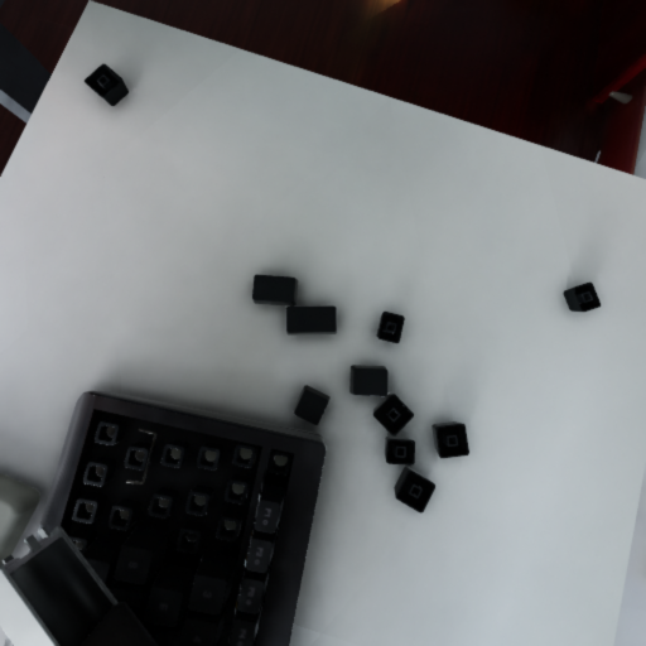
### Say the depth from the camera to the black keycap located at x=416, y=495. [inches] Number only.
4.9

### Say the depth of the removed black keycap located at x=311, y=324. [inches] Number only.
5.2

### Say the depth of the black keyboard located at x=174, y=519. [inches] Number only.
4.9

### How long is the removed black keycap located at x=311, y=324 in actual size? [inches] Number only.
1.2

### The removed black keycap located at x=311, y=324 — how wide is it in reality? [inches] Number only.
0.7

